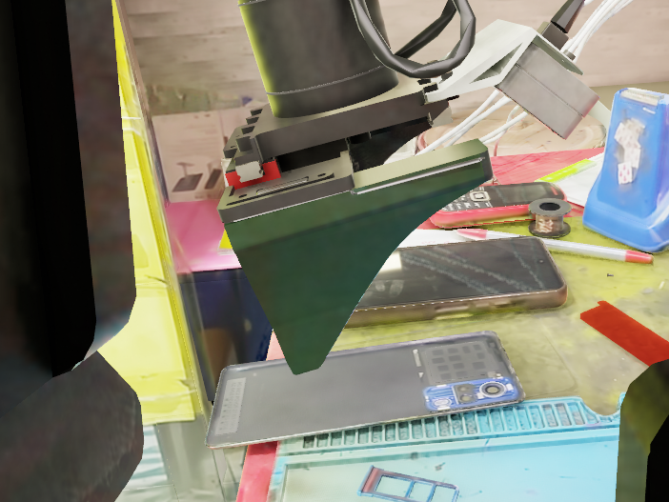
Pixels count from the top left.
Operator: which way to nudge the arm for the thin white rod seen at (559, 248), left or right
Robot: right
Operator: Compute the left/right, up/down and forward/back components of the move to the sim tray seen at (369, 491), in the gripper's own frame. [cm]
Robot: left 2.1 cm, down 12.5 cm, forward 17.0 cm
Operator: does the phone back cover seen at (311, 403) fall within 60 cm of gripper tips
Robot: yes
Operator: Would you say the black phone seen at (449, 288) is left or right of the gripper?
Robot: right
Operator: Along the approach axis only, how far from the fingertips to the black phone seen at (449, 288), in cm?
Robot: about 31.5 cm
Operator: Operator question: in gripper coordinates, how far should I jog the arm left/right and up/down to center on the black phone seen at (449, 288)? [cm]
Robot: right 1.8 cm, down 7.6 cm
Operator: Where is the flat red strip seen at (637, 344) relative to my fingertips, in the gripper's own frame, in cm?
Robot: right 12.1 cm, down 9.4 cm, forward 26.5 cm
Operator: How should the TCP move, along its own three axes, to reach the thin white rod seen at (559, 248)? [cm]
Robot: right 9.8 cm, down 6.4 cm, forward 37.4 cm
